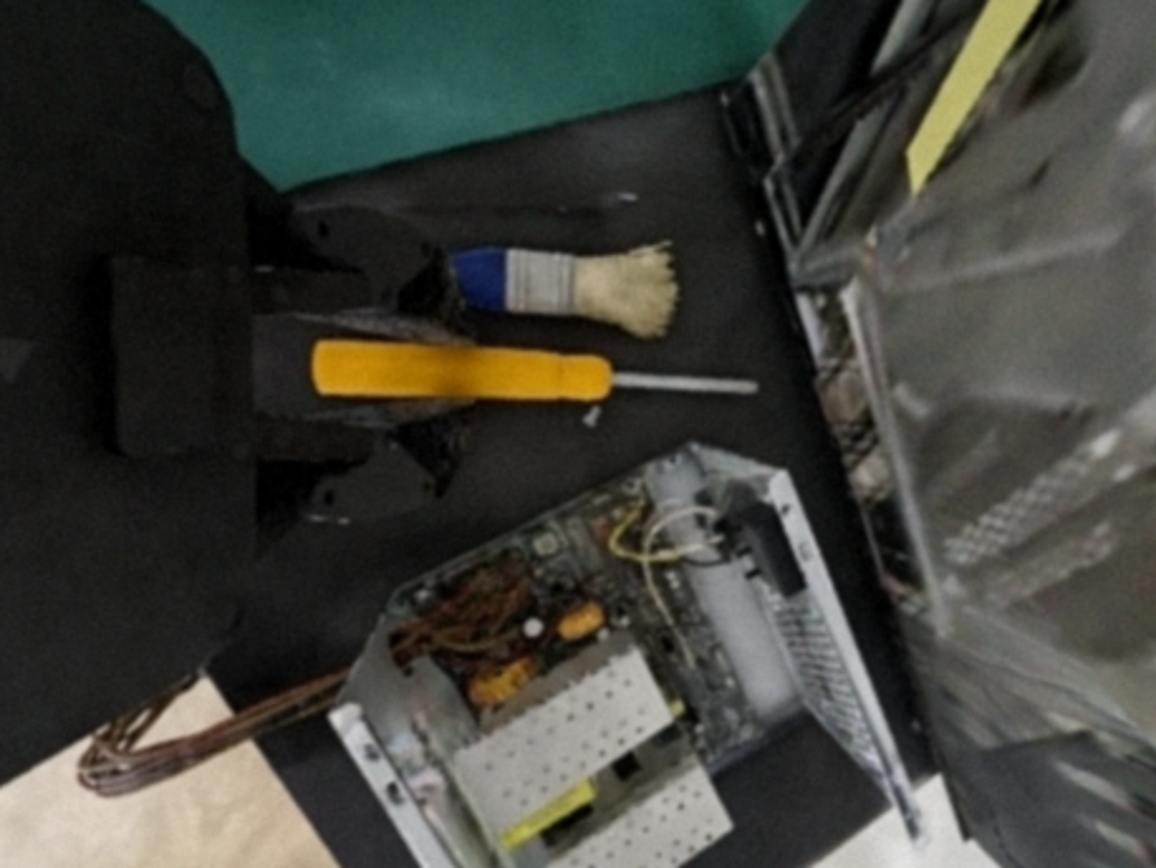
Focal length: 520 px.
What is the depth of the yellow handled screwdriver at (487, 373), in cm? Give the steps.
Physical size ≈ 16.8 cm
Edges: (313, 366), (756, 384)
Size in pixels = √((756 − 313)² + (384 − 366)²) = 443 px
Depth = focal length × physical size ÷ size in pixels = 520 × 16.8 ÷ 443 = 19.7 cm
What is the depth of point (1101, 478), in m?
0.140
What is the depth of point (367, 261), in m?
0.119
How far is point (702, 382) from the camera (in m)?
0.219
